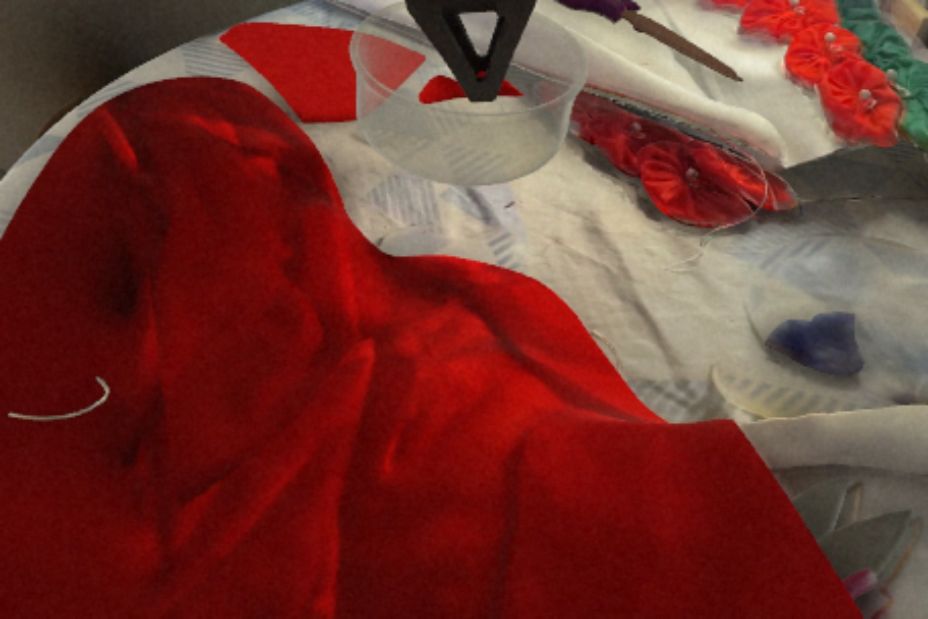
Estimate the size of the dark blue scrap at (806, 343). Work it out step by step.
Real size: about 4.3 cm
Opposite edges: (765, 343), (856, 343)
Size in pixels = 856 - 765 = 91 px
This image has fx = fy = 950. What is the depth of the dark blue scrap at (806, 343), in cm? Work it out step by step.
Depth = focal length * real size / size in pixels = 950 * 4.3 / 91 = 44.9 cm
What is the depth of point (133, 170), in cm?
52.1
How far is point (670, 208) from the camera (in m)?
0.53
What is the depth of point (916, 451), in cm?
29.8
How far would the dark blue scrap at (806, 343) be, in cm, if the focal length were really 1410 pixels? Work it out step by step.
Depth = focal length * real size / size in pixels = 1410 * 4.3 / 91 = 66.6 cm
